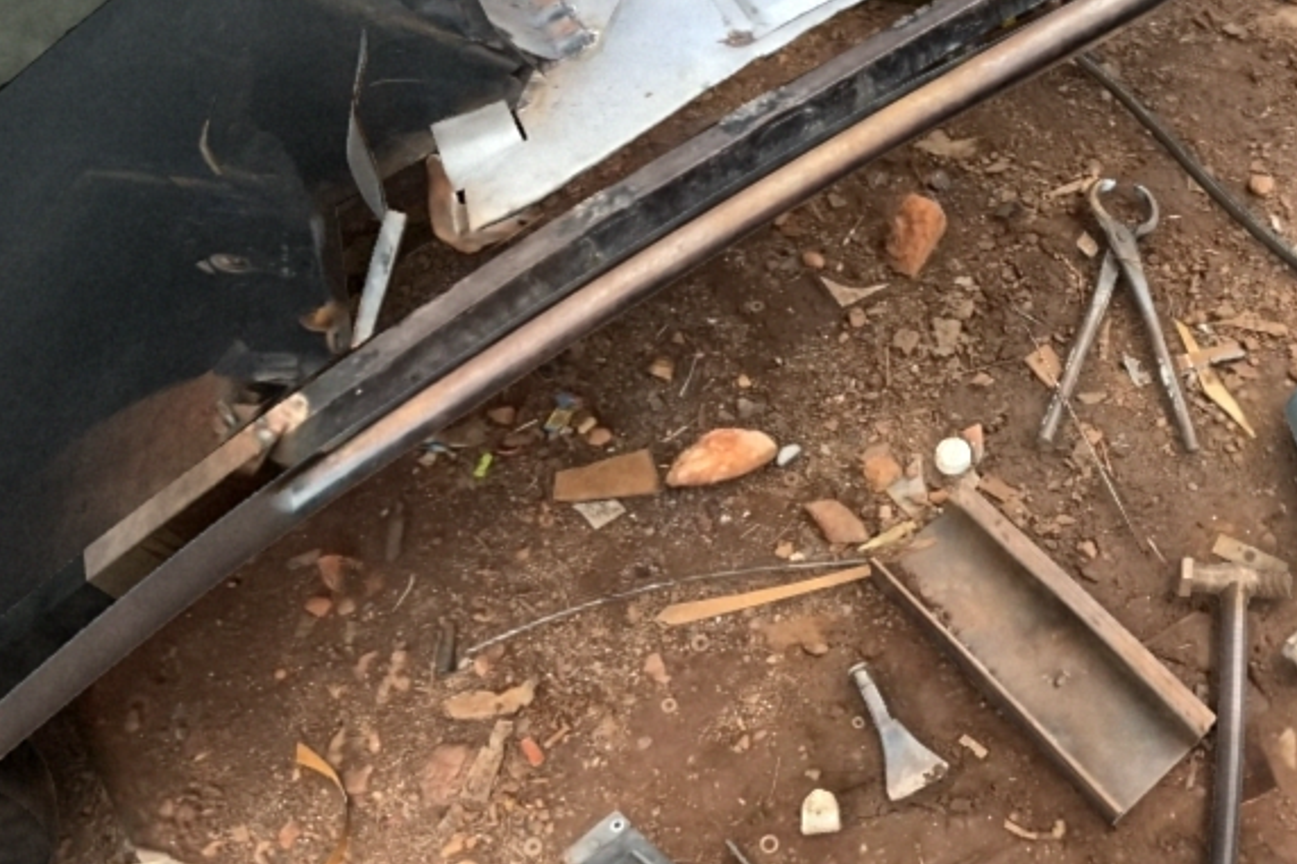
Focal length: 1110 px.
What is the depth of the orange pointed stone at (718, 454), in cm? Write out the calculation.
Actual span ≈ 10.5 cm
Edges: (669, 471), (768, 438)
Apparent span = sqrt((768 - 669)^2 + (471 - 438)^2) = 104 px
Distance from the camera = focal length * actual span / apparent span = 1110 * 10.5 / 104 = 112.1 cm
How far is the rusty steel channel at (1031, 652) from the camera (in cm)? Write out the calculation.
Actual span ≈ 12.4 cm
Edges: (988, 696), (1088, 596)
Apparent span = sqrt((1088 - 988)^2 + (696 - 596)^2) = 141 px
Distance from the camera = focal length * actual span / apparent span = 1110 * 12.4 / 141 = 97.6 cm
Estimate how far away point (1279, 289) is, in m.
1.079
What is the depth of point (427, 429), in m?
0.619
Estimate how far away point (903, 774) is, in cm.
92.6
